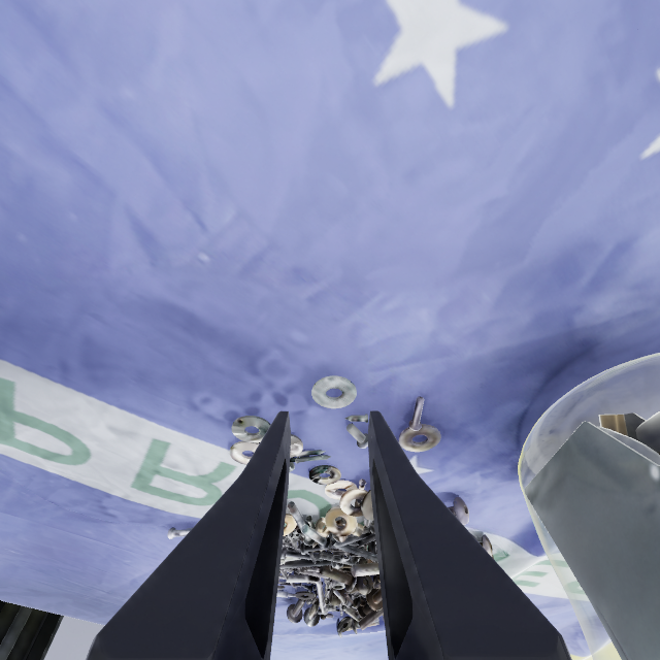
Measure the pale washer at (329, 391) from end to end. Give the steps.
Real size ≈ 1.7 cm
Edge pixels: (311, 391), (356, 391)
Size in the image = 356 - 311 = 45 px
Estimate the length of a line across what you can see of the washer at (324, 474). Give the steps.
Real size ≈ 1.5 cm
Edge pixels: (308, 474), (341, 474)
Size in the image = 341 - 308 = 33 px
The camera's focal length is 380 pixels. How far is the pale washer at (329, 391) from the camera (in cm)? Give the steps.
Distance from the camera = focal length × real size / size in the image = 380 × 1.7 / 45 = 14.4 cm
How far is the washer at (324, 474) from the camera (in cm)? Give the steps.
Distance from the camera = focal length × real size / size in the image = 380 × 1.5 / 33 = 17.3 cm
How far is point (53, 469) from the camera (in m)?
0.174
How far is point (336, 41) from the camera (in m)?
0.079
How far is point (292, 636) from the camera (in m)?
0.331
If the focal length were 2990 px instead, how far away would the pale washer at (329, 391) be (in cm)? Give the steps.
Distance from the camera = focal length × real size / size in the image = 2990 × 1.7 / 45 = 113.0 cm
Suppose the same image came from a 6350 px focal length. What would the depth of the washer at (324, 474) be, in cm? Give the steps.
Distance from the camera = focal length × real size / size in the image = 6350 × 1.5 / 33 = 288.6 cm
